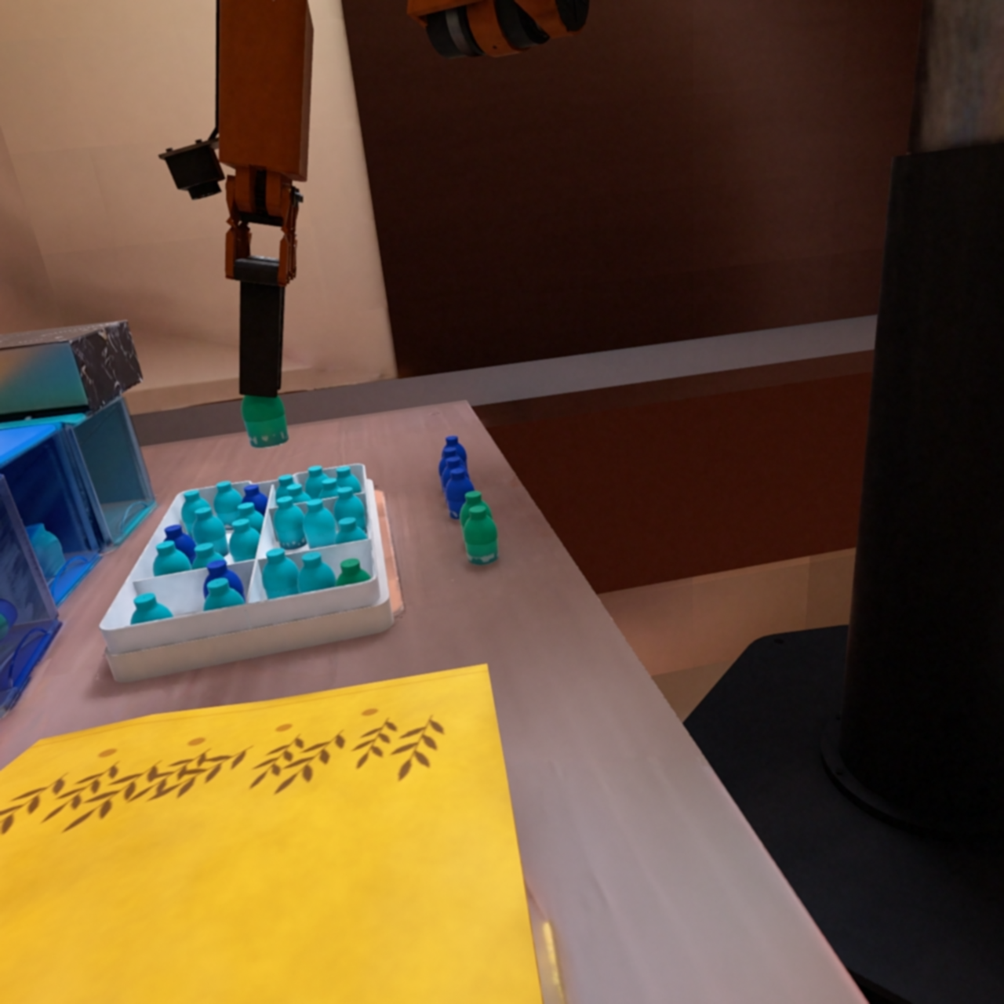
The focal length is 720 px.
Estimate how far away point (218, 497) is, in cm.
63.8
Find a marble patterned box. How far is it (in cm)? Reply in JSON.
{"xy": [49, 379], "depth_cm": 60.2}
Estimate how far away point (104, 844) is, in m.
0.22
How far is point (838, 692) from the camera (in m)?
0.87
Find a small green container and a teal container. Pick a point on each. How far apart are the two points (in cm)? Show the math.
Small green container: pixel (259, 413), depth ≈ 43.8 cm
Teal container: pixel (114, 453), depth ≈ 66.2 cm
Difference across the image ≈ 20.8 cm
Depth difference = 66.2 - 43.8 = 22.4 cm
Distance = √(difference across the image² + depth difference²) = √(20.8² + 22.4²) = 30.6 cm
